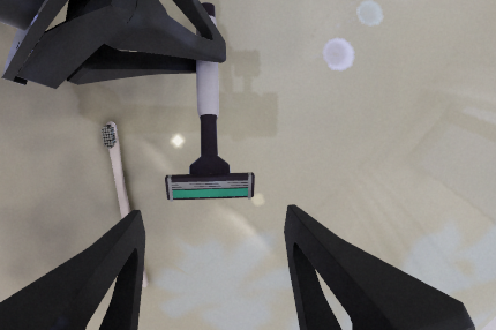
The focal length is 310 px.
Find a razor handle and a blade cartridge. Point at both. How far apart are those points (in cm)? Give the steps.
Razor handle: at (204, 73), depth ≈ 16.0 cm
Blade cartridge: at (201, 185), depth ≈ 13.4 cm
Difference across the image ≈ 5.7 cm
Depth difference = 16.0 − 13.4 = 2.6 cm
Distance = √(difference across the image² + depth difference²) = √(5.7² + 2.6²) = 6.3 cm
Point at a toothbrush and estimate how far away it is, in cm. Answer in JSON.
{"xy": [109, 142], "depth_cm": 25.3}
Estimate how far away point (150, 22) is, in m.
0.098
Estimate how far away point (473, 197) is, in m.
0.253
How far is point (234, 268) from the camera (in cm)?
30.0
